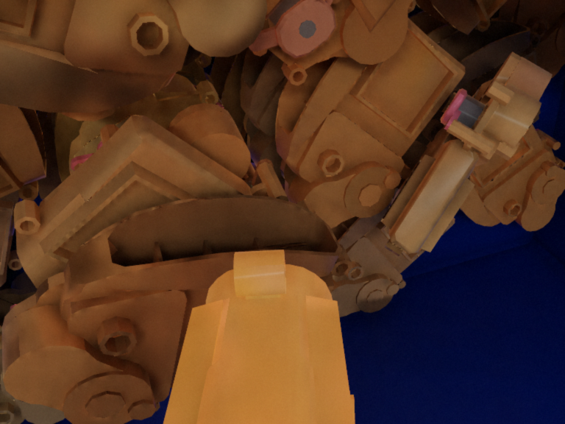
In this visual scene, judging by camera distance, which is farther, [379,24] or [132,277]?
[379,24]

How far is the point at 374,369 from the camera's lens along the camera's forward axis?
0.43m

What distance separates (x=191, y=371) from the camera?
4.05 inches

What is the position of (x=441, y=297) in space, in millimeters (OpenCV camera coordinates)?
(111, 60, 477)

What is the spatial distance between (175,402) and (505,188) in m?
0.39

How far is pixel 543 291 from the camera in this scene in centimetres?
47.7

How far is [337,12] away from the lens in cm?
25.2

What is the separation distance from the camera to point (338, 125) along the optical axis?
0.995ft

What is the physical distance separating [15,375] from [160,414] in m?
0.23

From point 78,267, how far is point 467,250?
36.6cm

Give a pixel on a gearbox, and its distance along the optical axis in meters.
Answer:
(505, 110), 0.290 meters

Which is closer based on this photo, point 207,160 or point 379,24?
point 207,160

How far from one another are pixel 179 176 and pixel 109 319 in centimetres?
4.9

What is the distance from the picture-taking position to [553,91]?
45.3 centimetres

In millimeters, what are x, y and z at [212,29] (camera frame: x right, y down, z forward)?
(-20, -52, 193)

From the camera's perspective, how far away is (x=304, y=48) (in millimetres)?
239

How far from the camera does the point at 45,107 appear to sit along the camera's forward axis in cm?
18.9

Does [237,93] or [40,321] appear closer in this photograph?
[40,321]
